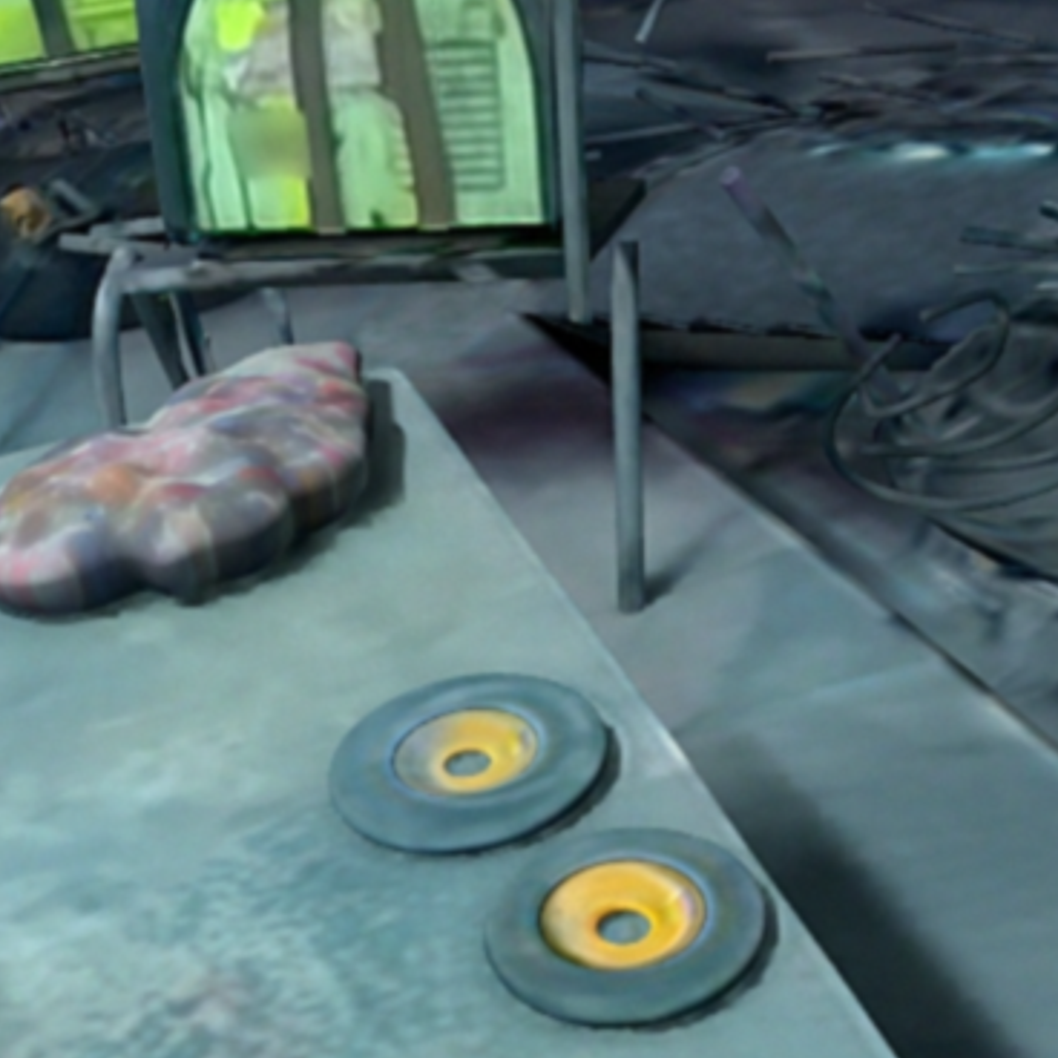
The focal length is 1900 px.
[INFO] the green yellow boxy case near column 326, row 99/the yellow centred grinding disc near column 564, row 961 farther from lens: the green yellow boxy case
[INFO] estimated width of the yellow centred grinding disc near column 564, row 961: 3 in
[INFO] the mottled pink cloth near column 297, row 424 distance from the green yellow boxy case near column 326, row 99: 23 in
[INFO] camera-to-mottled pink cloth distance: 32 in
